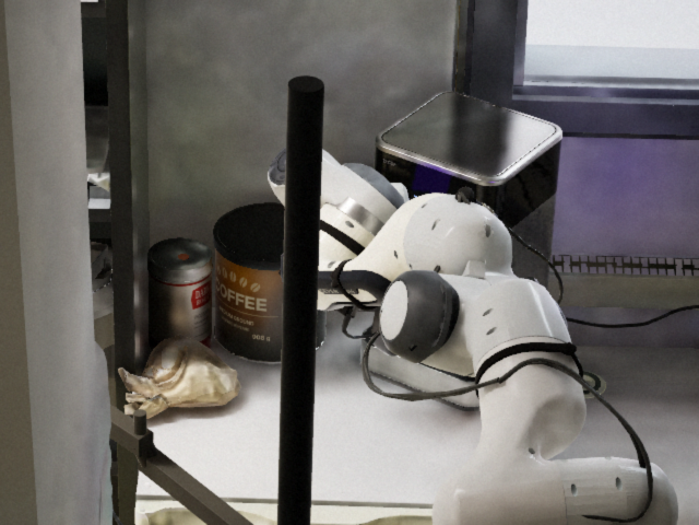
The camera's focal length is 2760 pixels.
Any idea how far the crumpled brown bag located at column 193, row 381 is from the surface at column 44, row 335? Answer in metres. ~1.6 metres.
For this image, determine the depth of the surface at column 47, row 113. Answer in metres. ~2.2 metres.
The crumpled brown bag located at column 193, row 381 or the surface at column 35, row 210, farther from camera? The crumpled brown bag located at column 193, row 381.
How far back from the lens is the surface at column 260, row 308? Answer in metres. ~3.8 metres.
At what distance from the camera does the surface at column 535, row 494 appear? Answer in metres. ~2.8 metres.
